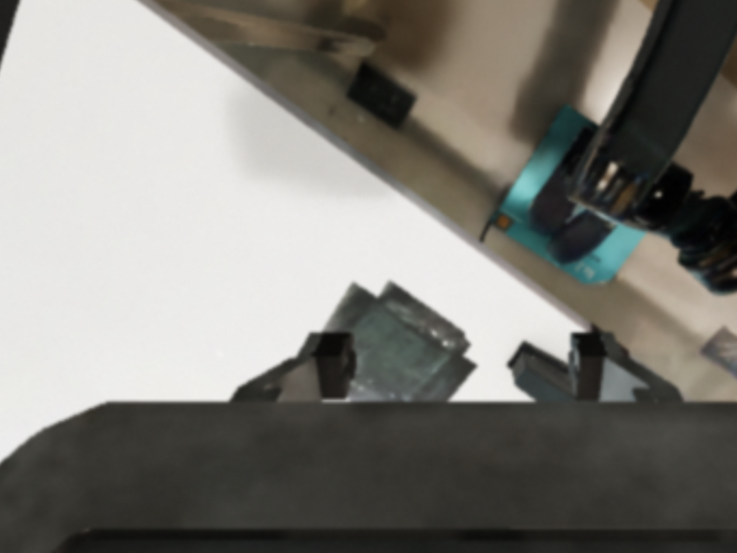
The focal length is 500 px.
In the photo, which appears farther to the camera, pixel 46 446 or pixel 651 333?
pixel 651 333

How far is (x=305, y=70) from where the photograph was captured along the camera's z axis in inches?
47.19

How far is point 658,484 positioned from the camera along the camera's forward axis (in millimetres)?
96

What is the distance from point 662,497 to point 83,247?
0.612 metres

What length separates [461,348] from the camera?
0.491m

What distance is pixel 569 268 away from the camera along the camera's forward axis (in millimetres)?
1115

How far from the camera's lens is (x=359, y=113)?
3.912ft

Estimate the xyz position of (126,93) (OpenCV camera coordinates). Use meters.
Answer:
(-0.208, -0.169, 0.507)

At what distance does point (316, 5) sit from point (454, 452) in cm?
121.2

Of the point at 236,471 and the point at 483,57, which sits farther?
the point at 483,57

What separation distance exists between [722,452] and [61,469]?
14.6 cm

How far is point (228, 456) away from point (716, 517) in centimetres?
10.4

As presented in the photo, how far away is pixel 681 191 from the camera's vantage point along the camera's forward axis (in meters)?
0.542

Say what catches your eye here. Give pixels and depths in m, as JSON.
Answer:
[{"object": "teal flat panel", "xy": [604, 266], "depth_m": 1.083}]

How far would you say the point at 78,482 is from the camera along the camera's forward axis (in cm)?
12.5

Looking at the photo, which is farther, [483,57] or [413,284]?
[483,57]

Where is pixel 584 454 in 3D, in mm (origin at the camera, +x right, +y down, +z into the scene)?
(50, 40, 106)

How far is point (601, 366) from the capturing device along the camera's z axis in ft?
0.497
